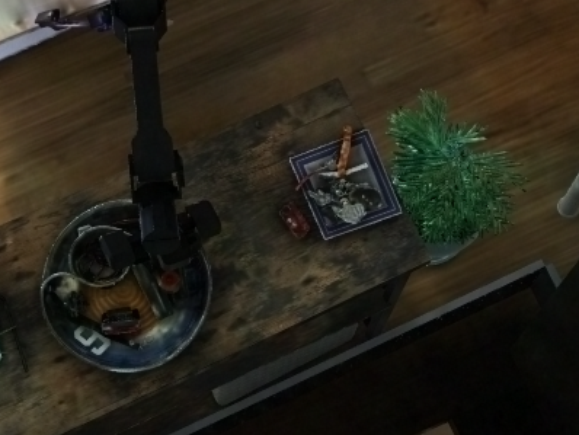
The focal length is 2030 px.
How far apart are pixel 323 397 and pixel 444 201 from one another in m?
0.552

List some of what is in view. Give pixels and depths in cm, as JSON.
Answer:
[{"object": "potted pine", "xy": [448, 216], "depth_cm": 371.8}]

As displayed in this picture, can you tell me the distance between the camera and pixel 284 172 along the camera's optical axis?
11.113 feet

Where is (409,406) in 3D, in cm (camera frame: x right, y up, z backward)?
(24.0, -37.8, -406.5)

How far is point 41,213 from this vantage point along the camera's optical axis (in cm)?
334.3

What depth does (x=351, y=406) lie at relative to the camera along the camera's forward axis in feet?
13.314

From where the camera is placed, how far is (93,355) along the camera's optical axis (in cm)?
325.4

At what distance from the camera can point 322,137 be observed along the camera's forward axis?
3.408 metres

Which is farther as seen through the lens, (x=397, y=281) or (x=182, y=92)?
(x=182, y=92)

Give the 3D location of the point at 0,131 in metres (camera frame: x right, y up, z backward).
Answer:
(-0.593, 0.176, -4.171)

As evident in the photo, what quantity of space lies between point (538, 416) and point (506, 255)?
338 mm

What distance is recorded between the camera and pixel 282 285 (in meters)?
3.334

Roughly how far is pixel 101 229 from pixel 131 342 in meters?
0.191

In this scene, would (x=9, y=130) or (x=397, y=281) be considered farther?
(x=9, y=130)

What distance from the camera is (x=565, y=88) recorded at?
4271mm

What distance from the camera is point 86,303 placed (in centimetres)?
327.5

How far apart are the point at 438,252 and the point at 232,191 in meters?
0.748
